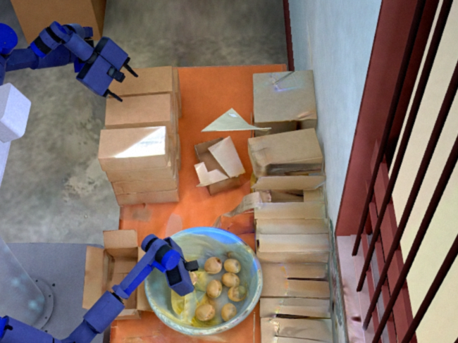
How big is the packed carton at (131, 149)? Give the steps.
Real size ≈ 21.0 cm
Edges: (98, 151), (168, 147)
Size in pixels = sqrt((168 - 98)^2 + (151 - 147)^2) = 70 px
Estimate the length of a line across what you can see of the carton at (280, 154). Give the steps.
Real size ≈ 21.4 cm
Edges: (250, 159), (321, 149)
Size in pixels = sqrt((321 - 250)^2 + (159 - 149)^2) = 72 px
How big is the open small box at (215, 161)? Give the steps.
Real size ≈ 18.7 cm
Edges: (209, 140), (224, 191)
Size in pixels = sqrt((224 - 209)^2 + (191 - 140)^2) = 53 px
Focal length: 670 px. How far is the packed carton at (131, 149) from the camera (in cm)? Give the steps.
Depth = focal length * real size / size in pixels = 670 * 21.0 / 70 = 201.0 cm
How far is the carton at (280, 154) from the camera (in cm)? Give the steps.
Depth = focal length * real size / size in pixels = 670 * 21.4 / 72 = 199.1 cm
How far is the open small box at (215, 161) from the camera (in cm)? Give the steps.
Depth = focal length * real size / size in pixels = 670 * 18.7 / 53 = 236.4 cm
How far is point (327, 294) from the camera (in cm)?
191.8
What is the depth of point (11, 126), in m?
1.475
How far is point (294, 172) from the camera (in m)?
2.051
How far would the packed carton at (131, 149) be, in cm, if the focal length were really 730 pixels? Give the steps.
Depth = focal length * real size / size in pixels = 730 * 21.0 / 70 = 219.0 cm
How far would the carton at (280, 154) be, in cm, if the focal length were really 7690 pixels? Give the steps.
Depth = focal length * real size / size in pixels = 7690 * 21.4 / 72 = 2285.6 cm
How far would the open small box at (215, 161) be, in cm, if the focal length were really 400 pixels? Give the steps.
Depth = focal length * real size / size in pixels = 400 * 18.7 / 53 = 141.1 cm
